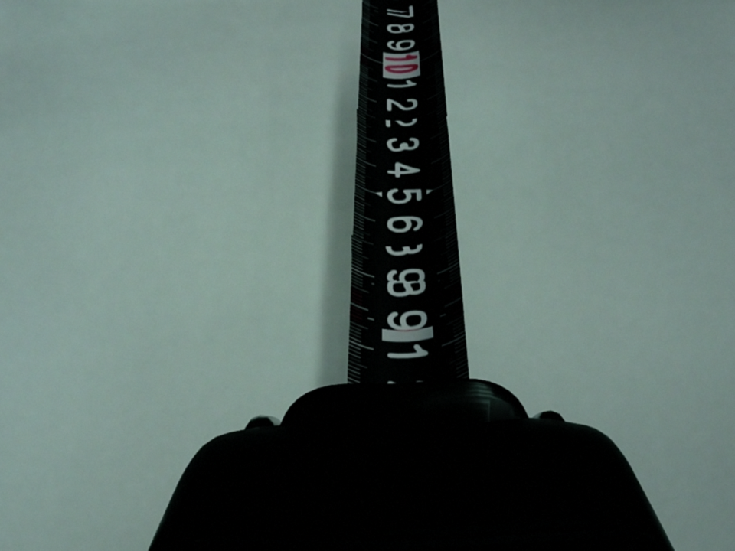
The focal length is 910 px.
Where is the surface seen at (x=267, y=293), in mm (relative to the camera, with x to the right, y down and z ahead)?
(-29, 5, 266)

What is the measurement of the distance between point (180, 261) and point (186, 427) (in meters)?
0.066

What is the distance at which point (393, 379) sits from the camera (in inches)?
6.59

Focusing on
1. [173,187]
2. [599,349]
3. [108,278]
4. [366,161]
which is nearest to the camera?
[366,161]

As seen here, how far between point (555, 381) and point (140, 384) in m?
0.109

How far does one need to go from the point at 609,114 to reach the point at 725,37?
0.076 m

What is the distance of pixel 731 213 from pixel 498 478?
0.236 m

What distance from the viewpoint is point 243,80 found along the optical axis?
0.360 m

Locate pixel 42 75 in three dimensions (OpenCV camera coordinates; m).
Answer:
(-0.132, -0.082, 0.374)

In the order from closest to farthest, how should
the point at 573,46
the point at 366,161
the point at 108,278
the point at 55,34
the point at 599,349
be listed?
the point at 366,161 < the point at 599,349 < the point at 108,278 < the point at 573,46 < the point at 55,34

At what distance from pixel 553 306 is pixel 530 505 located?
19.4 cm

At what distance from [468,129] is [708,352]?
0.124 metres

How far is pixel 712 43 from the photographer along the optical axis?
35.6cm

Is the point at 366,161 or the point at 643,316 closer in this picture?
the point at 366,161

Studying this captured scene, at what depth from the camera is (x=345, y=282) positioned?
26.8cm

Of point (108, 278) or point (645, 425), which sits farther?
point (108, 278)

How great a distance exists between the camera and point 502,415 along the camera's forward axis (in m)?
0.079

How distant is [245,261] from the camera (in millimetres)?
278

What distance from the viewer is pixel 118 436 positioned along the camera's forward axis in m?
0.231

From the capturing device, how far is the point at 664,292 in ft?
0.835

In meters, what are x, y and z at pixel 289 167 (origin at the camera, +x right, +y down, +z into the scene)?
(-0.027, -0.037, 0.313)

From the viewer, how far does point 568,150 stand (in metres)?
0.309

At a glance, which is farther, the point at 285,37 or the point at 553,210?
the point at 285,37
